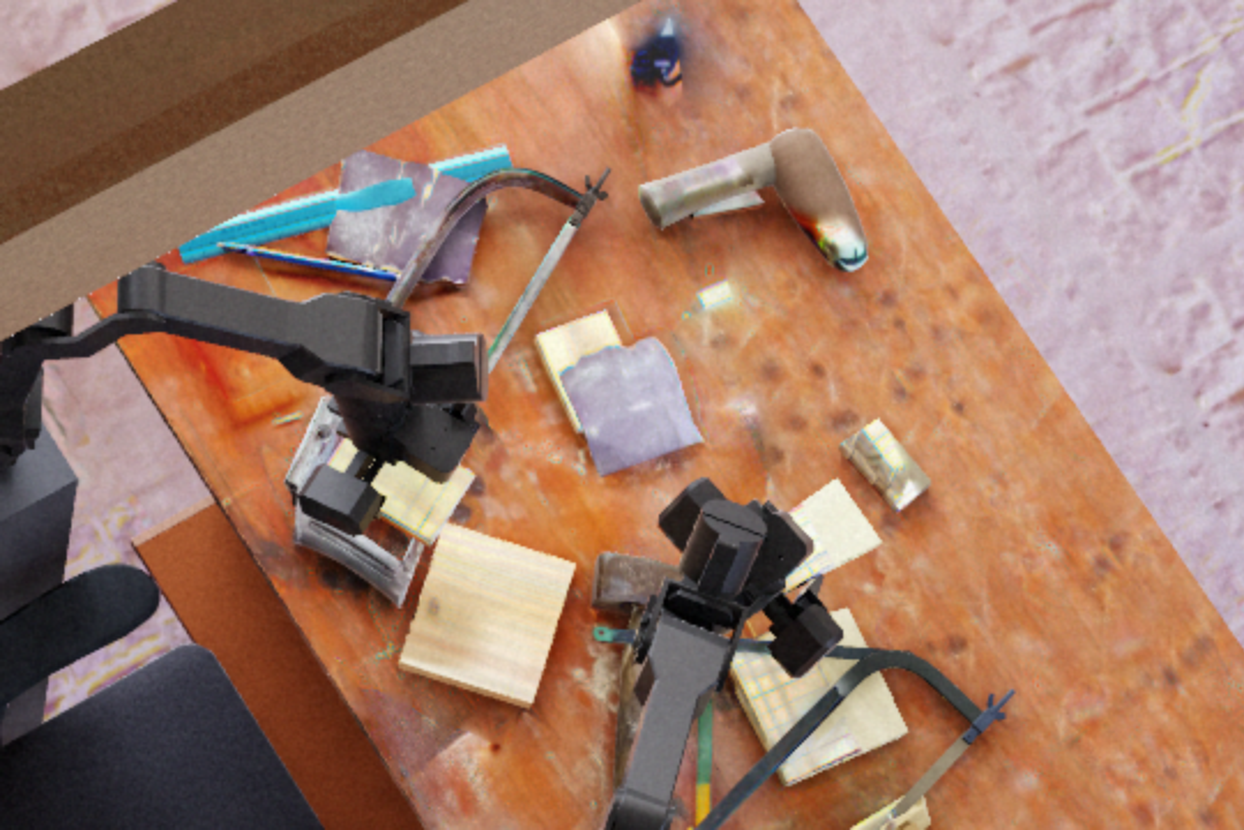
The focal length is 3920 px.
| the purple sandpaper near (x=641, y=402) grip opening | 0.10 m |
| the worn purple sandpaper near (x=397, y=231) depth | 3.54 m |
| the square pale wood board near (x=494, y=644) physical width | 0.12 m |
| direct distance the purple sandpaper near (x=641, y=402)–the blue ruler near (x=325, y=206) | 0.34 m |
